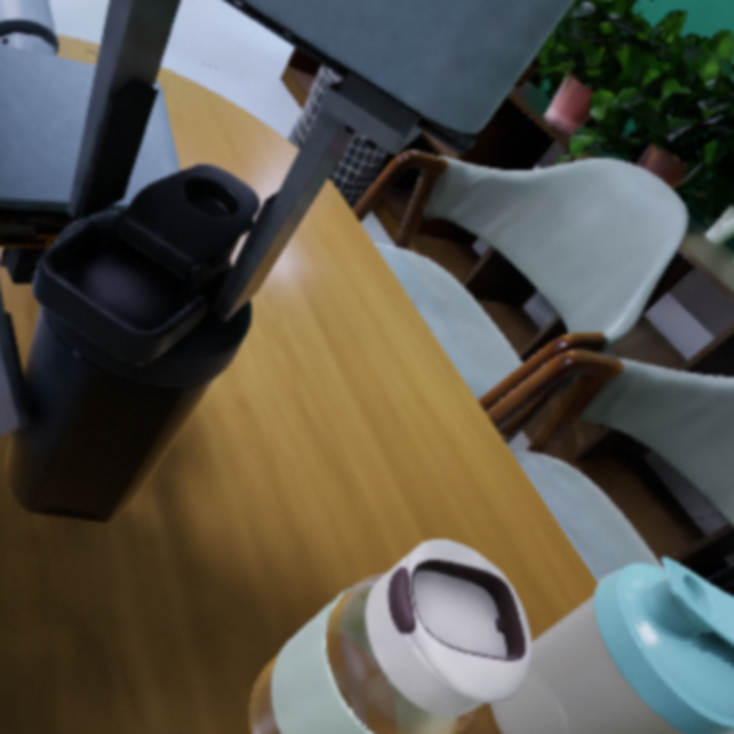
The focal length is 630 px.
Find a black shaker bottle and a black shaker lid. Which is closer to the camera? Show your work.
Black shaker bottle: at (92, 443), depth: about 28.4 cm
Black shaker lid: at (134, 278), depth: about 23.8 cm
Comparison: 23.8 < 28.4
Closer: black shaker lid
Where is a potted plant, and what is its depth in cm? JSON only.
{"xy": [702, 78], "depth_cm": 147.2}
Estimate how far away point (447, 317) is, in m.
1.165
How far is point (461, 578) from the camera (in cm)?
29.3
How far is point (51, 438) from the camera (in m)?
0.279
